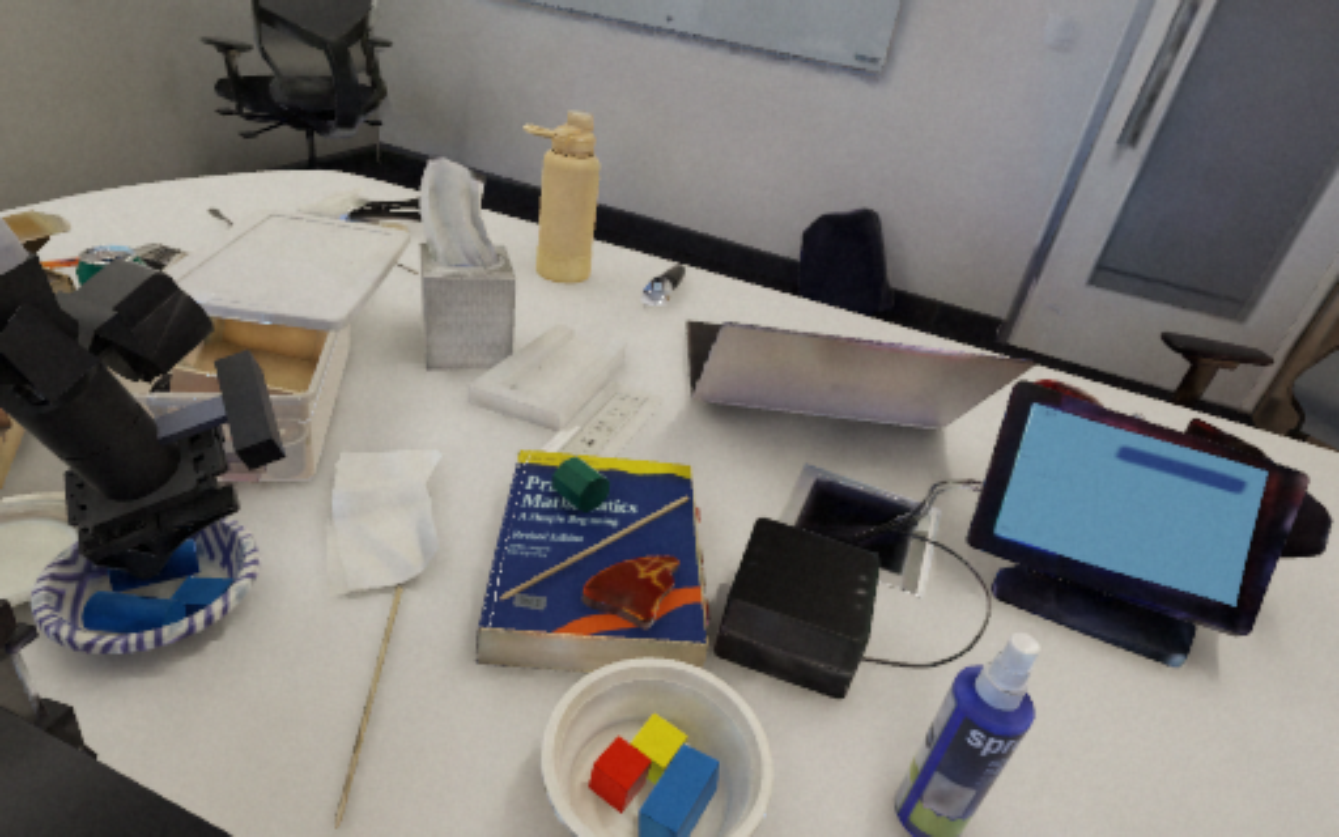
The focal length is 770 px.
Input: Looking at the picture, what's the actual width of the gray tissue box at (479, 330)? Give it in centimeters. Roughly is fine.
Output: About 11 cm.
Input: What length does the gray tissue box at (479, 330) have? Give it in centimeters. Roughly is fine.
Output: About 25 cm.
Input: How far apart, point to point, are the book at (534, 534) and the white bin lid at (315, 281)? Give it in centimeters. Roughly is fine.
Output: About 43 cm.
